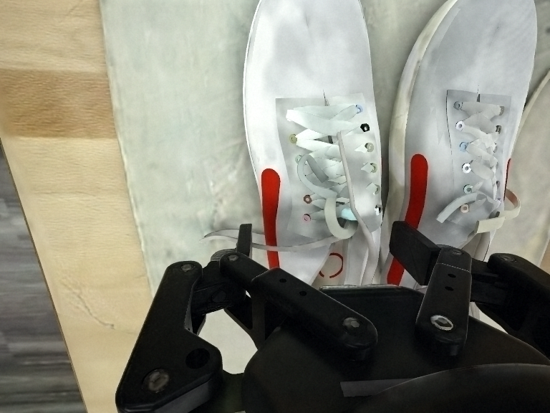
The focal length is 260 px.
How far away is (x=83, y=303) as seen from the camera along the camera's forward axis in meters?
0.232

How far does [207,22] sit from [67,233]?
189mm

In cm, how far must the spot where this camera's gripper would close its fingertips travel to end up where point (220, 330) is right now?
15.5

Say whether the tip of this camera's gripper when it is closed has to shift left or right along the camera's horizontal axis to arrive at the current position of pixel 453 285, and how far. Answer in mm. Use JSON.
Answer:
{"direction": "right", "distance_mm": 32}

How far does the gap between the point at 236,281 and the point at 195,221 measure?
12.2 centimetres

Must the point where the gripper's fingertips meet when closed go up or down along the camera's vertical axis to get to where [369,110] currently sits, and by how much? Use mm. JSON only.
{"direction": "up", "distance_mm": 68}

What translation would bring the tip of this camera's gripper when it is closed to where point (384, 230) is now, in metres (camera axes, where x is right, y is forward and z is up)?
(0.062, 0.042, -0.006)

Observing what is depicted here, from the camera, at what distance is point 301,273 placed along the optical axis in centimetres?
16.6

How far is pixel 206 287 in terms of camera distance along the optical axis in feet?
0.345

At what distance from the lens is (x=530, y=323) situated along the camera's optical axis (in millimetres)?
97

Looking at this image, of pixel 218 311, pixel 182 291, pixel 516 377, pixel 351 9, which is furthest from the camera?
pixel 218 311

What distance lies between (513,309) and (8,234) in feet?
5.114

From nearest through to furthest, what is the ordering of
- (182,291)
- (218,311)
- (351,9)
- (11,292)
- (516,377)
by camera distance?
(516,377)
(182,291)
(351,9)
(218,311)
(11,292)

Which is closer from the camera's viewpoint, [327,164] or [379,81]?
[327,164]

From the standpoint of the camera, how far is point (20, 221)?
1.072 metres

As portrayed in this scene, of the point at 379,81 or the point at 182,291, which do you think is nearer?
the point at 182,291

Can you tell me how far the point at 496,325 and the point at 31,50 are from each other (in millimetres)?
464

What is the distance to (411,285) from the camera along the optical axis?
0.179 metres

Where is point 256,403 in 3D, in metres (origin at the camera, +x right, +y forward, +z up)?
(-0.004, 0.060, -0.045)

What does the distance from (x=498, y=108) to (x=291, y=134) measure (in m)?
0.126

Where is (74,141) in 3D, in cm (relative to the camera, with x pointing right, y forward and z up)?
(-14.2, 18.5, 4.6)

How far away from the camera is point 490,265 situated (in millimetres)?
113

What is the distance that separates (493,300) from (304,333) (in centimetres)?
9.3

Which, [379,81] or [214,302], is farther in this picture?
[379,81]

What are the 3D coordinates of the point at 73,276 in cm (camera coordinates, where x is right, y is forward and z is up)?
(-17.1, 22.2, -5.9)

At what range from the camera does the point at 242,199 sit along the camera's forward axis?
0.679 feet

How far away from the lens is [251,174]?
200 millimetres
